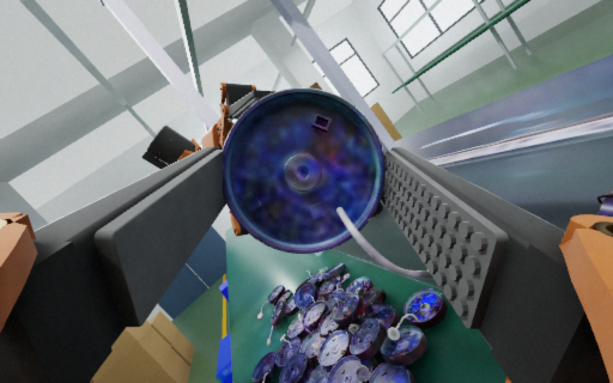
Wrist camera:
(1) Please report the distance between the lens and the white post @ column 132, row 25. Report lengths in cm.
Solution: 73.1 cm.
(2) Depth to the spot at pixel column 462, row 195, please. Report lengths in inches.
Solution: 2.2 in.
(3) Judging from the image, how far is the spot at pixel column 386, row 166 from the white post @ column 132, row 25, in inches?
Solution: 36.4 in.
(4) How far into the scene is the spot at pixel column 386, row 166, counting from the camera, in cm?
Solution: 10.0 cm.
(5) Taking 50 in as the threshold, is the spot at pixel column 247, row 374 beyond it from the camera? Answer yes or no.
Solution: No.
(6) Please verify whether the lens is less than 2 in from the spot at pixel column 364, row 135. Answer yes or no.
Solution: No.
